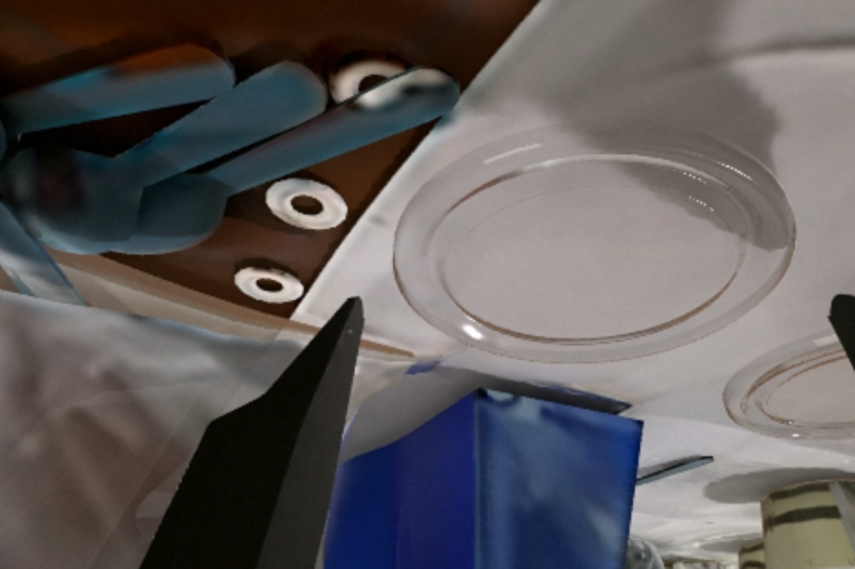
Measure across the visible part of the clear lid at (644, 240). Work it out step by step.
Physical size ≈ 7.5 cm
Edge pixels: (394, 240), (796, 240)
Size in the image = 796 − 394 = 402 px
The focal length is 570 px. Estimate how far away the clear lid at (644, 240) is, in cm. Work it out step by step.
Depth = focal length × physical size ÷ size in the image = 570 × 7.5 ÷ 402 = 10.6 cm
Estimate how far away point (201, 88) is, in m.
0.083
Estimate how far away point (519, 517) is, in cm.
14.7
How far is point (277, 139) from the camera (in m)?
0.090
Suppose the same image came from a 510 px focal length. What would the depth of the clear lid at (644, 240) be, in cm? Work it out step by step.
Depth = focal length × physical size ÷ size in the image = 510 × 7.5 ÷ 402 = 9.5 cm
